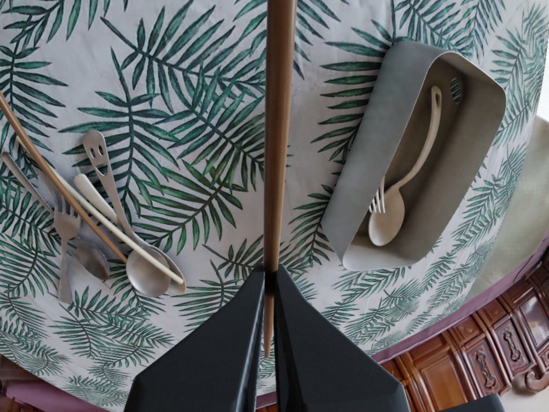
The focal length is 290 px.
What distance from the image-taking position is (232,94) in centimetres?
19.7

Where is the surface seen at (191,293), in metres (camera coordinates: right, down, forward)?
(-0.097, 0.102, 0.314)

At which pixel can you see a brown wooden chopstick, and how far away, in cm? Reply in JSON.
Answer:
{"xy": [12, 116], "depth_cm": 11.9}

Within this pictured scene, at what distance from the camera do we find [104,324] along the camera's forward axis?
314 mm

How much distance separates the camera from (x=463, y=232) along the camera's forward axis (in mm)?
406

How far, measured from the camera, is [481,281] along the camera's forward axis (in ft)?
1.980

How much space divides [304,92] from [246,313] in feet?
0.606

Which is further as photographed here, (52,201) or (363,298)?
(363,298)

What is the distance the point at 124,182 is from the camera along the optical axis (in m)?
0.213

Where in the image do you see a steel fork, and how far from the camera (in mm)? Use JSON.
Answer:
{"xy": [72, 227], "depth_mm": 215}

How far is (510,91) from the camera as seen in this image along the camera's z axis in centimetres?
25.6

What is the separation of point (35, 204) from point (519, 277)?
1.912 m

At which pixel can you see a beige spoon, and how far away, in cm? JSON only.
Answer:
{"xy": [394, 213], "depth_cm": 30.9}

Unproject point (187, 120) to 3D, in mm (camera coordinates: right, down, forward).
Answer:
(-65, -63, 200)

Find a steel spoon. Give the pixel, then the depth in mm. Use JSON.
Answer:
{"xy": [94, 138], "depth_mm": 181}

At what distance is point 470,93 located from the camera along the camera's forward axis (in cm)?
23.5

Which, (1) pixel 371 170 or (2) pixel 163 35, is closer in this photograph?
(2) pixel 163 35

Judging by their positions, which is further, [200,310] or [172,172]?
[200,310]

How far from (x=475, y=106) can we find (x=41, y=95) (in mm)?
390

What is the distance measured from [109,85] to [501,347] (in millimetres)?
1802

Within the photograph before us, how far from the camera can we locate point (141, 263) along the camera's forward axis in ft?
0.845
